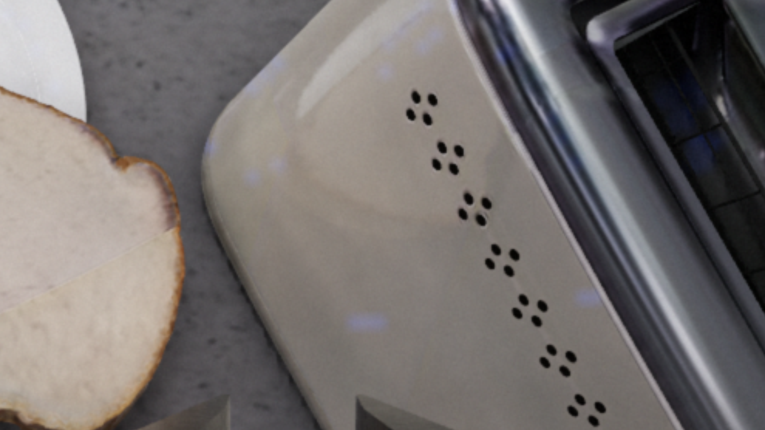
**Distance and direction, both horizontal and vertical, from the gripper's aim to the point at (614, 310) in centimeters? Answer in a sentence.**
Move 7.1cm to the right and 0.9cm up to align with the point at (614, 310).

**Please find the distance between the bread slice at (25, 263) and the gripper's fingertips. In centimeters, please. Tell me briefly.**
My estimate: 13.4cm.

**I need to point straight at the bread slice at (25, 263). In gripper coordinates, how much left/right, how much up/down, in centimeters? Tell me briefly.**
Move the gripper 7.9cm to the left and 1.1cm down.

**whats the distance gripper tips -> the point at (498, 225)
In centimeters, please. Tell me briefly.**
About 7.3cm.

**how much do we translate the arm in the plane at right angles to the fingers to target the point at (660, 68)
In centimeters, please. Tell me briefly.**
It needs 9.7cm to the right and 5.1cm up.

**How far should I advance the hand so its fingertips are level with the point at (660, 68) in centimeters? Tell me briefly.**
8.7cm or so.

